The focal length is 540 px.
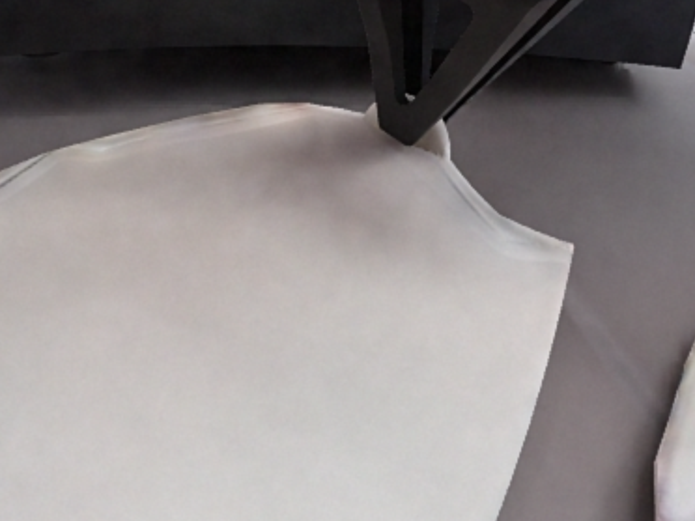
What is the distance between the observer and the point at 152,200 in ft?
0.48

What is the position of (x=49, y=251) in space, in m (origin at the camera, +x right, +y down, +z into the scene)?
(-0.076, 0.000, 0.124)

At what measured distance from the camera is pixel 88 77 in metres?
0.28

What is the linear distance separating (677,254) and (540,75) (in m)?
0.22

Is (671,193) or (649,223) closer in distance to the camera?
(649,223)

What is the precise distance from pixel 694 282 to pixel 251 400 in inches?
7.67

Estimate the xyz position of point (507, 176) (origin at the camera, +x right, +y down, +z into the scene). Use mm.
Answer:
(77, -39, 251)

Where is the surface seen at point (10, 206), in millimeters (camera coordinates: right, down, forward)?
(-97, -13, 134)

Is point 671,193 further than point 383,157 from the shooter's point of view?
Yes

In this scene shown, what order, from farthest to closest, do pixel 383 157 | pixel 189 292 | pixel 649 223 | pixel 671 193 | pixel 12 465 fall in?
1. pixel 671 193
2. pixel 649 223
3. pixel 383 157
4. pixel 189 292
5. pixel 12 465

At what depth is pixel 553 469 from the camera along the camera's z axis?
0.431 feet

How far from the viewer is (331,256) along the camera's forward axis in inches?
5.60

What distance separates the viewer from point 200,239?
5.45 inches

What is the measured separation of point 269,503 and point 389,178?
0.373 feet

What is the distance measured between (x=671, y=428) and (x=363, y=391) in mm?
91

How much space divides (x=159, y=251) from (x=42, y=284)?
3.2 cm

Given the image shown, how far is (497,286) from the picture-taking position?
0.485ft

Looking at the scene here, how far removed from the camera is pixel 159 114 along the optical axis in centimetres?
25.4

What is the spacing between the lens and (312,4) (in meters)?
0.25

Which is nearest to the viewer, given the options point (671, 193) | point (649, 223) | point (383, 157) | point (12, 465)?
point (12, 465)

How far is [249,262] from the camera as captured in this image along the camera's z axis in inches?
5.31

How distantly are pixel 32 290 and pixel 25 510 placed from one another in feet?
0.19
